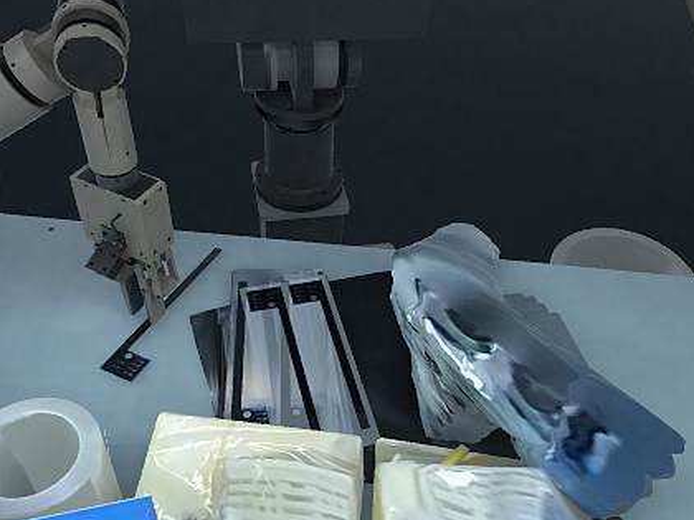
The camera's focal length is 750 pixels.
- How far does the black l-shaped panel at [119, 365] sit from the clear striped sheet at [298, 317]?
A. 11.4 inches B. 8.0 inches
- B. 8.0 inches
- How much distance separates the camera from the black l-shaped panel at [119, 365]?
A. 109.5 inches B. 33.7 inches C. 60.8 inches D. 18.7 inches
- B. 33.7 inches
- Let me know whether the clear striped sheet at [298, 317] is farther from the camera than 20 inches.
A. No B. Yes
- B. Yes
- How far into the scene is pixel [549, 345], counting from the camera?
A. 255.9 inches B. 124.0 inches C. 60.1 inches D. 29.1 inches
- D. 29.1 inches
